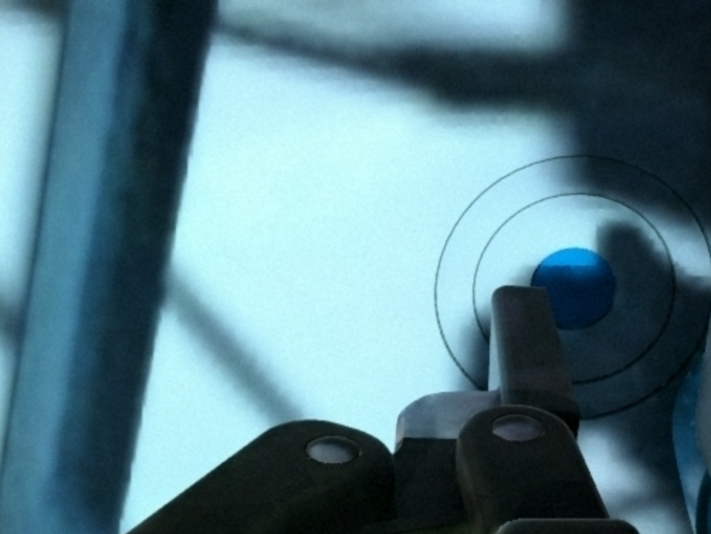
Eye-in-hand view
Q1. Is the closest approach of the TCP's axis to point <557, 266> within 1.9 in? (yes/no)
A1. Yes

Q2. How much more must the gripper move forward for its fingers to be level with point <537, 202> (inches)? A rough figure will do.
A2. 4

Q3. How much reach is still needed along the approach axis to get level with point <557, 266> (inches)? A rough figure will do.
A3. 4

